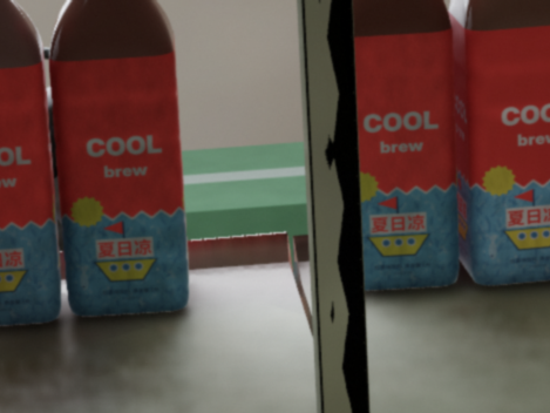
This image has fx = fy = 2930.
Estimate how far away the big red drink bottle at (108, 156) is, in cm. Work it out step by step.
Real span ~ 8.5 cm
Opposite edges: (56, 160), (181, 152)
Span in pixels = sqrt((181 - 56)**2 + (160 - 152)**2) = 125 px
Distance from the camera = focal length * real span / span in pixels = 2930 * 8.5 / 125 = 199.2 cm
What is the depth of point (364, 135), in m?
1.987
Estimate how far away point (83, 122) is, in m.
1.962
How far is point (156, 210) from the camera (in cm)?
198.5
